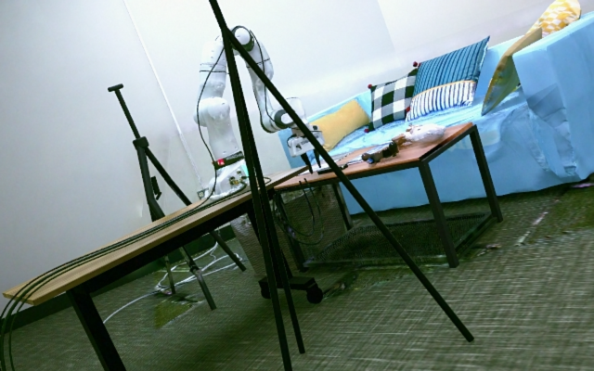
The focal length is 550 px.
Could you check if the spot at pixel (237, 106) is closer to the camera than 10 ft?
yep
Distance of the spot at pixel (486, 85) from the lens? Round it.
11 ft
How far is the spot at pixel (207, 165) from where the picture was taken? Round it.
13 ft
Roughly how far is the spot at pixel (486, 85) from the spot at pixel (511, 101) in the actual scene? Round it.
2 ft
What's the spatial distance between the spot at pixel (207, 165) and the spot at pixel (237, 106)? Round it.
8 ft
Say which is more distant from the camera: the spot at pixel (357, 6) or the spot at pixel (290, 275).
the spot at pixel (357, 6)
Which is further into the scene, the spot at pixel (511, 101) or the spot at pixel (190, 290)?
the spot at pixel (190, 290)
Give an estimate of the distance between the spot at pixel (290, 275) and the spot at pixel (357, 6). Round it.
8 ft
